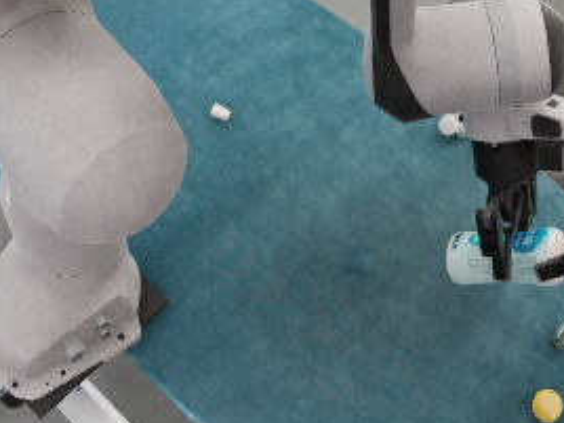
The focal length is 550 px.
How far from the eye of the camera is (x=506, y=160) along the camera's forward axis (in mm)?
526

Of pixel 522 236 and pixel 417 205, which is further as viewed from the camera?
pixel 417 205

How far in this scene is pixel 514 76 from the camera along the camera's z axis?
1.316 feet

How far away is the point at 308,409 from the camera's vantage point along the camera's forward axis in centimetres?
59.9

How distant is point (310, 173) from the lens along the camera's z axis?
78.3 centimetres

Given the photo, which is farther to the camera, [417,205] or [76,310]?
[417,205]

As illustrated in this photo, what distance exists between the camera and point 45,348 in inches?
19.69

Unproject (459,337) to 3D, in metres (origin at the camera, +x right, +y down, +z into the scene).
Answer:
(0.235, 0.169, 0.689)

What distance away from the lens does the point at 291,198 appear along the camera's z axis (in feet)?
2.47

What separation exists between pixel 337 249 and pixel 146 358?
28.8cm

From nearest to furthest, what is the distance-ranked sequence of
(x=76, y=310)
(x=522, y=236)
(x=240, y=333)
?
(x=76, y=310)
(x=522, y=236)
(x=240, y=333)

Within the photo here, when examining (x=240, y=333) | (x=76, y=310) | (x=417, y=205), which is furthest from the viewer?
(x=417, y=205)

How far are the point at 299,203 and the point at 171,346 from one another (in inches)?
10.54

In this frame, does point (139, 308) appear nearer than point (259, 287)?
Yes

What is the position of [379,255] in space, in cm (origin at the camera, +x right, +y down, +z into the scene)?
(13.2, 6.0, 73.3)

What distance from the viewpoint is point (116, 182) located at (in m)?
0.28

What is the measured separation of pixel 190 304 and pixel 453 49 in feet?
1.35

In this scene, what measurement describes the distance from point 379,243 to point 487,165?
0.23 meters

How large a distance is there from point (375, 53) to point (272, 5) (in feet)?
2.08

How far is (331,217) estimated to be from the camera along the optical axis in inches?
29.50

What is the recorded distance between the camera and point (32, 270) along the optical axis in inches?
18.62

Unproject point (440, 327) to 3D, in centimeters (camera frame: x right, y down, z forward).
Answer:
(20.9, 15.4, 69.2)

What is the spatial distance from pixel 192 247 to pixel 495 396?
438mm
